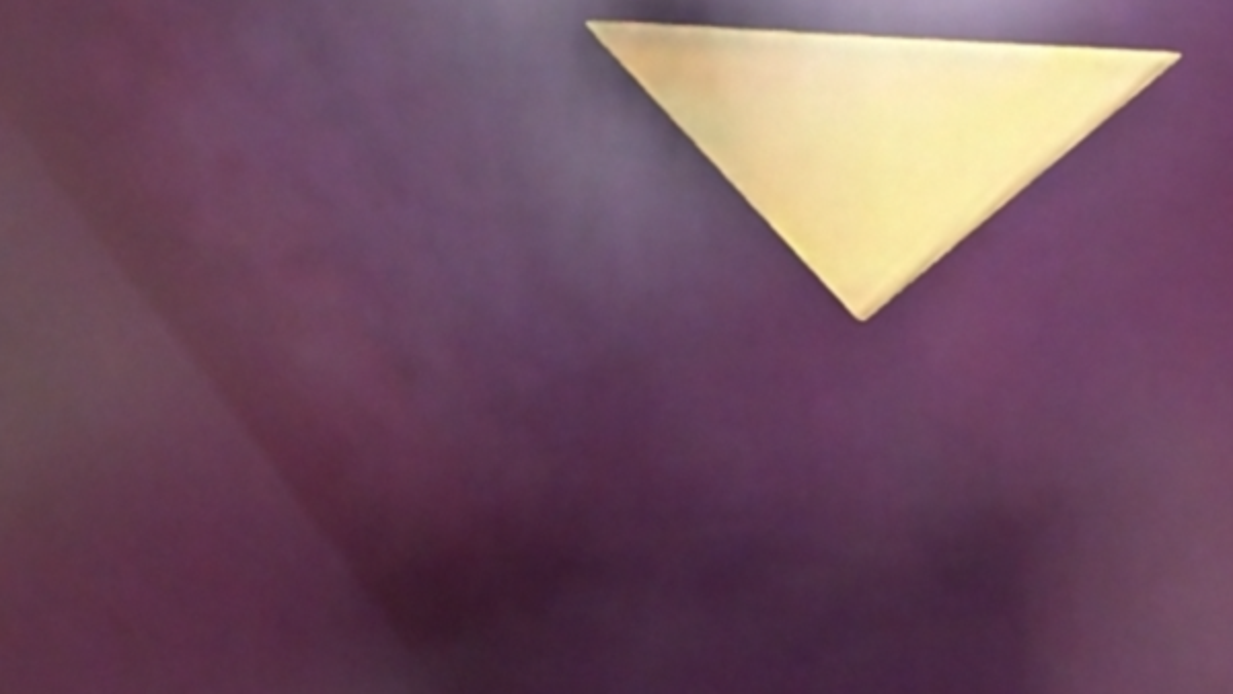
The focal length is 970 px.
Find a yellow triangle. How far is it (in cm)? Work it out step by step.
Pixel: (884, 122)
Opposite edges: (868, 318), (883, 35)
Size in the image = √((883 - 868)² + (318 - 35)²) = 283 px
Physical size ≈ 3.3 cm
Distance = focal length · physical size / size in the image = 970 · 3.3 / 283 = 11.3 cm
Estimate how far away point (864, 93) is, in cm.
11.1
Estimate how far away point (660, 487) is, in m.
0.14
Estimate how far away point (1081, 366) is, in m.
0.13
